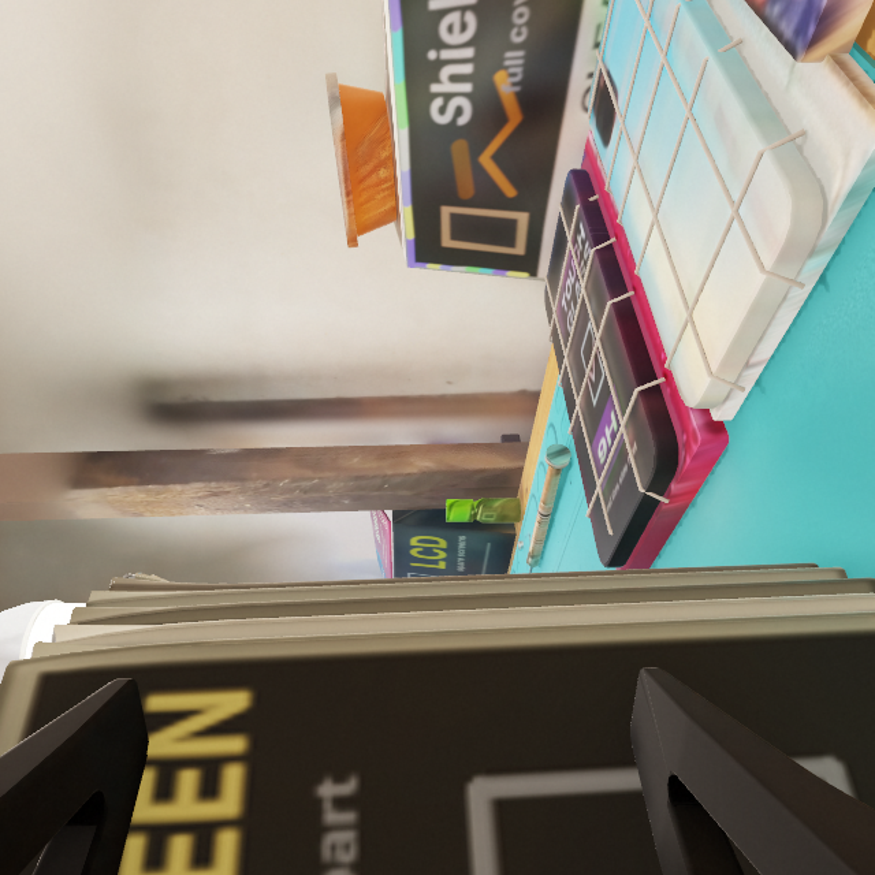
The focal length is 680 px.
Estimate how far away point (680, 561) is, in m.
0.240
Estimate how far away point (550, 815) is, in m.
0.102
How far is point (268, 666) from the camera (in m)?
0.111
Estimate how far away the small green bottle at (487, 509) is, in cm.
55.0
